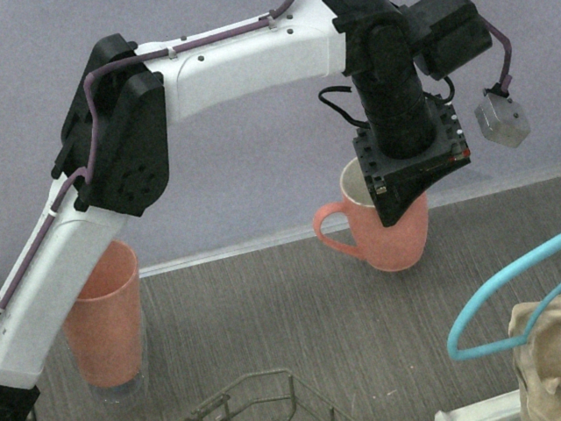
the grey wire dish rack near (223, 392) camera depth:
6.8 ft
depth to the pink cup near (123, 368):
7.1 ft
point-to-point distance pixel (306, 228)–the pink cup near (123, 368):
1.2 ft
